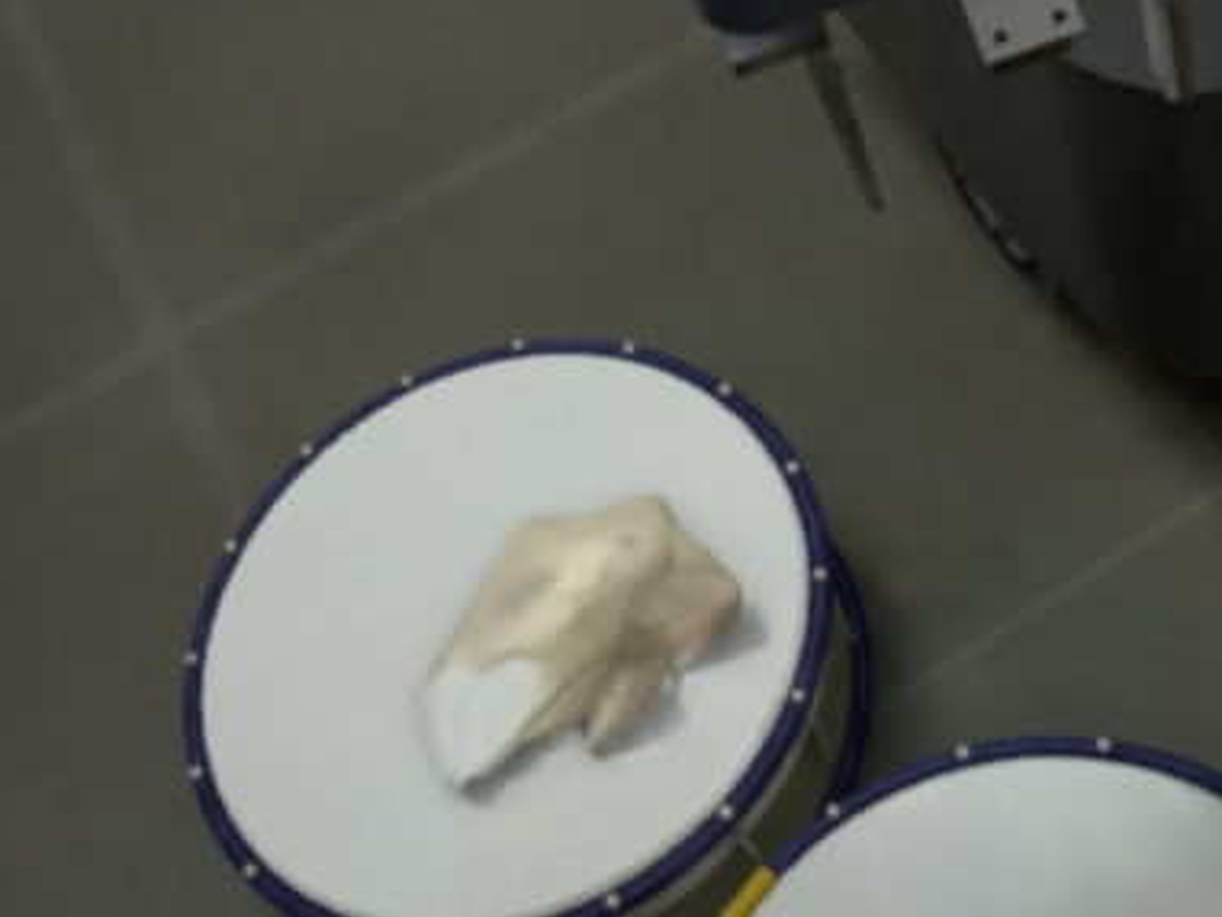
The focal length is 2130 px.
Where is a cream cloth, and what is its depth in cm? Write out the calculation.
Location: (541, 629)
Opposite edges: (434, 757), (678, 527)
Span in pixels = √((678 − 434)² + (757 − 527)²) = 335 px
Physical span ≈ 19.3 cm
Depth = focal length × physical span ÷ span in pixels = 2130 × 19.3 ÷ 335 = 122.7 cm
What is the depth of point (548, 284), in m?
1.64
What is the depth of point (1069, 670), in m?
1.38
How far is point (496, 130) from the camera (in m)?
1.74
